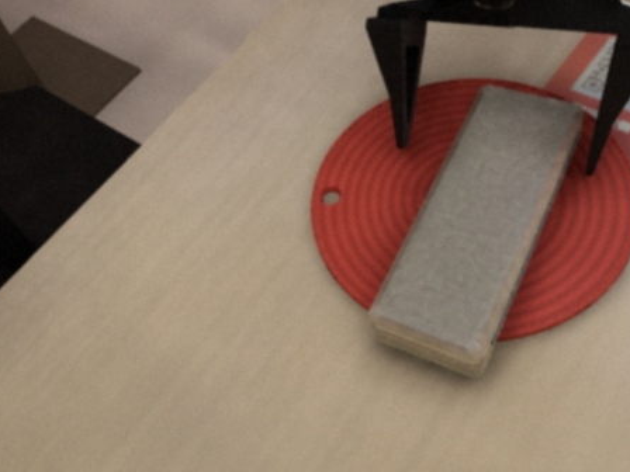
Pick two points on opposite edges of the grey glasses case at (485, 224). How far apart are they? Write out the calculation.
Physical span ≈ 6.0 cm
Edges: (424, 200), (535, 245)
Apparent span = √((535 - 424)² + (245 - 200)²) = 120 px
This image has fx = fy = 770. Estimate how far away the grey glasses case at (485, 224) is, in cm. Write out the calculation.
Distance = focal length · physical span / apparent span = 770 · 6.0 / 120 = 38.5 cm
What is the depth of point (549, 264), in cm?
39.9
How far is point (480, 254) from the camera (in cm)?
38.2
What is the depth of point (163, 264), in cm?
46.1
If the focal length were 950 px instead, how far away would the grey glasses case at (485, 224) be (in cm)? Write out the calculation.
Distance = focal length · physical span / apparent span = 950 · 6.0 / 120 = 47.5 cm
